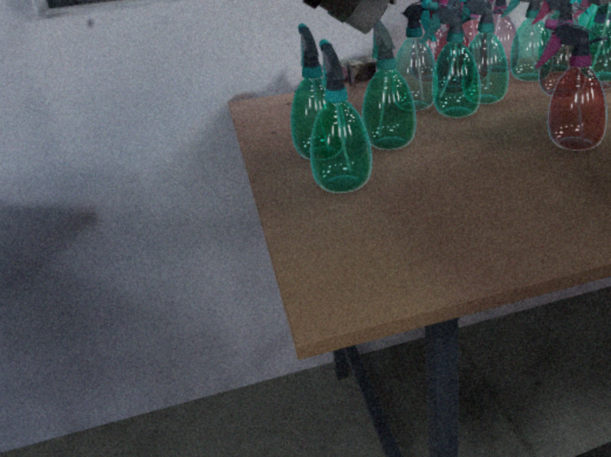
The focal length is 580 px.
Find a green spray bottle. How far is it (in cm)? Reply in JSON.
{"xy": [335, 161], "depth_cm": 77.0}
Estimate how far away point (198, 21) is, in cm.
113.6
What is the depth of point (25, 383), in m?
1.31
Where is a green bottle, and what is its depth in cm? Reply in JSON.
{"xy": [465, 98], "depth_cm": 101.4}
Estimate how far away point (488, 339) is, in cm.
160.2
